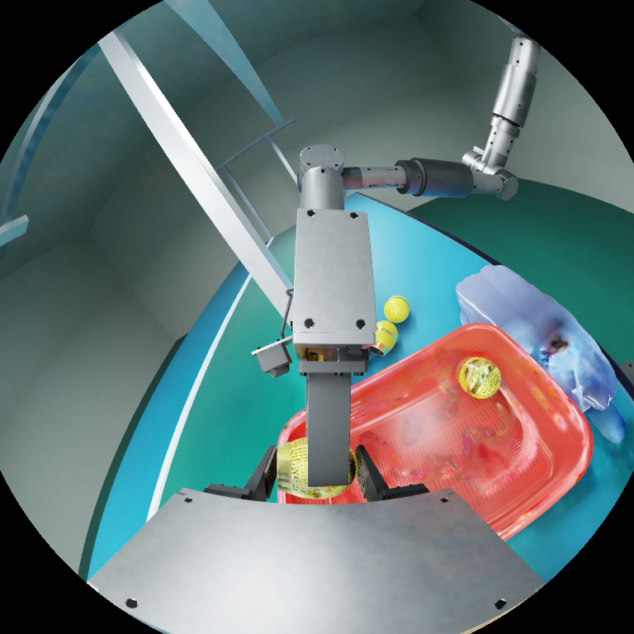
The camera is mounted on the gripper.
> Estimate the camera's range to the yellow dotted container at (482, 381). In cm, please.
Maybe 25.0 centimetres.
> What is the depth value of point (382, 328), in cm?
About 43.3 centimetres from the camera.
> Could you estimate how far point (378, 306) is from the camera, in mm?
Looks like 581 millimetres.
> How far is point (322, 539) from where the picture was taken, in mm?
Maybe 69 millimetres.
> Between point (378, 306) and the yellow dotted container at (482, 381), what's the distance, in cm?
Best guess: 35.3 centimetres.
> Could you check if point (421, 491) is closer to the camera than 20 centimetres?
yes
